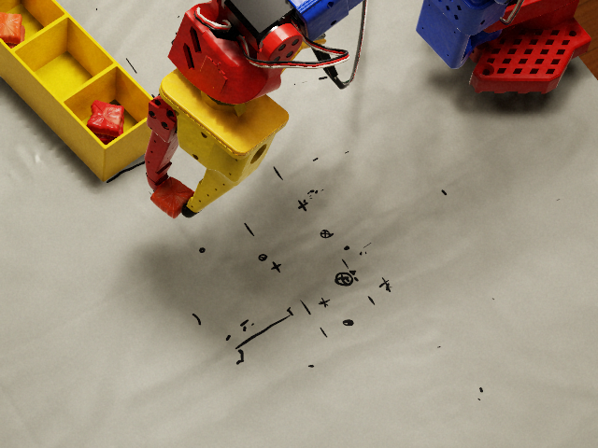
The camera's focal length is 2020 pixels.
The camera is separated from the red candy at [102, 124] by 128cm.
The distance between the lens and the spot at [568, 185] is 133cm.
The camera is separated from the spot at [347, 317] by 126cm.
